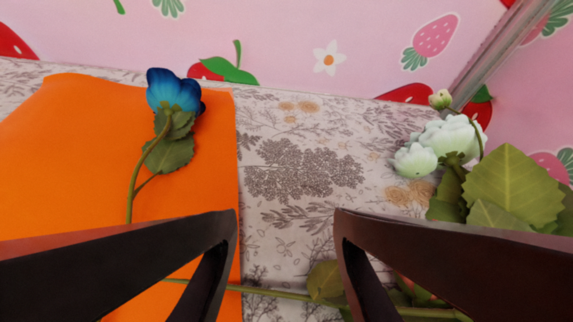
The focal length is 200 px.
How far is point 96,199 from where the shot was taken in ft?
0.590

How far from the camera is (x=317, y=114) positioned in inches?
13.29

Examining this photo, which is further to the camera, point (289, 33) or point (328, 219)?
point (289, 33)

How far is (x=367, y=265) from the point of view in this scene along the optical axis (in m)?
0.063

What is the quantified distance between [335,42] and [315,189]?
284 millimetres

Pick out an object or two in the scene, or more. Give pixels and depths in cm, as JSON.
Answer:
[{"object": "blue fake flower", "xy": [182, 96], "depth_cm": 24.4}]

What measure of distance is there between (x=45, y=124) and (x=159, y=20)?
0.237 meters

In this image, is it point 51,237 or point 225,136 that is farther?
point 225,136

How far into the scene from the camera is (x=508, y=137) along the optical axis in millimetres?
319

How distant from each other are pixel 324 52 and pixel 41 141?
0.414 metres

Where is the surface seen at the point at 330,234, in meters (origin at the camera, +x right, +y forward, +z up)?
(0.045, 0.196, -0.074)

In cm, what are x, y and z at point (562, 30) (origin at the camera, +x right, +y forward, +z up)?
(37.9, 26.9, 18.0)

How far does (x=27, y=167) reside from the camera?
18.9 centimetres

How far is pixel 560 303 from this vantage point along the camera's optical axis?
1.6 centimetres

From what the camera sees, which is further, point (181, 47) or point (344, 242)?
point (181, 47)

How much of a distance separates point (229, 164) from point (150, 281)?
21.3 cm

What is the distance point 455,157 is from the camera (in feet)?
0.778

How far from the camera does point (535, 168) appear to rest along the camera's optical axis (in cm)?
17.9
